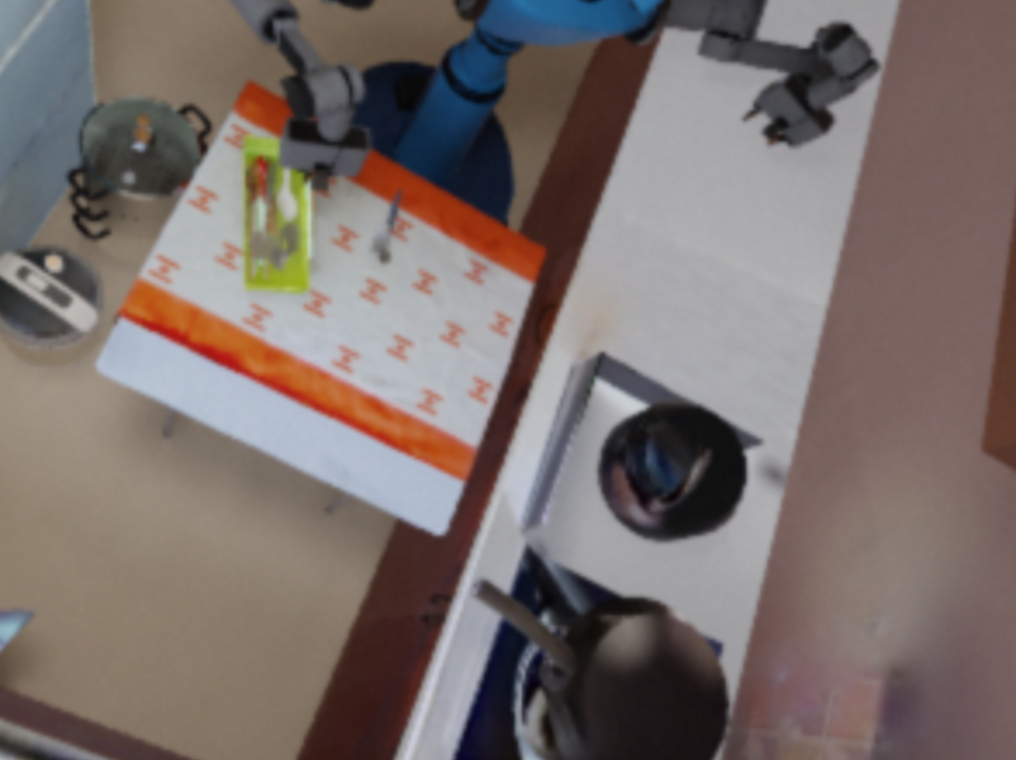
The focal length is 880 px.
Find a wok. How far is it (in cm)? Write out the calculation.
Position in the image: (609, 665)
Opposite edges: (549, 704), (690, 623)
Apparent size = √((690 - 549)² + (704 - 623)²) = 163 px
Actual size ≈ 26.1 cm
Distance = focal length · actual size / apparent size = 880 · 26.1 / 163 = 140.9 cm
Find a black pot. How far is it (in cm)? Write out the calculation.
Position in the image: (672, 450)
Opposite edges: (598, 471), (745, 471)
Apparent size = 745 - 598 = 147 px
Actual size ≈ 25.9 cm
Distance = focal length · actual size / apparent size = 880 · 25.9 / 147 = 155.0 cm
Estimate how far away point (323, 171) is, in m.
1.475
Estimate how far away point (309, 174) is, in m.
1.510
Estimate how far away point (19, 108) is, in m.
1.712
